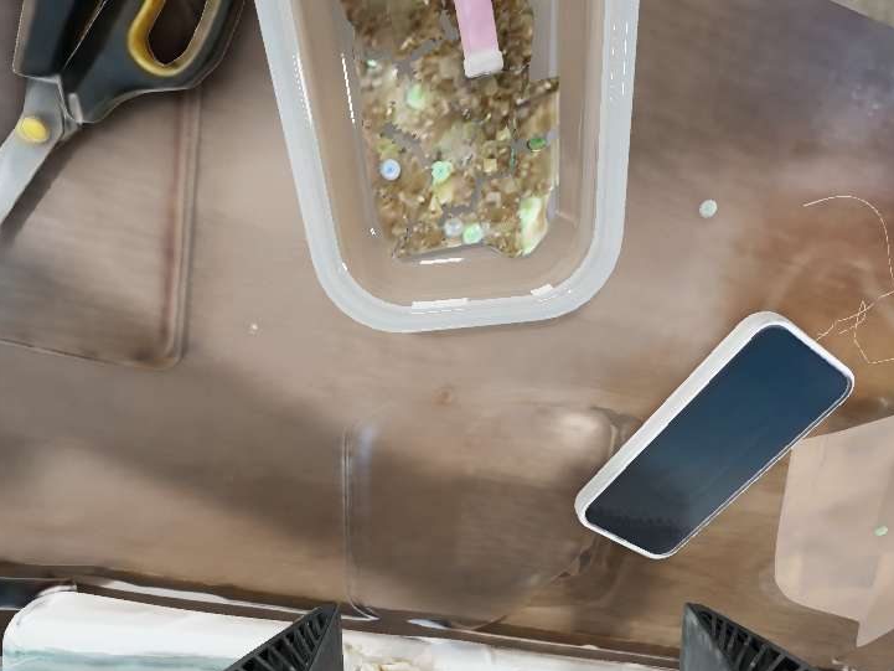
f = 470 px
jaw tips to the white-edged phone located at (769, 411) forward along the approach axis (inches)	4.3
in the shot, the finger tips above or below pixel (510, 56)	below
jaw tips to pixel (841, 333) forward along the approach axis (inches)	4.2
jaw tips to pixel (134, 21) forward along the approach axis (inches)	1.2
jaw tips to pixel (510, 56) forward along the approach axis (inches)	1.8
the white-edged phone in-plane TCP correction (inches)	right 6.3 / up 1.5
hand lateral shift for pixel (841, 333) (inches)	right 7.6
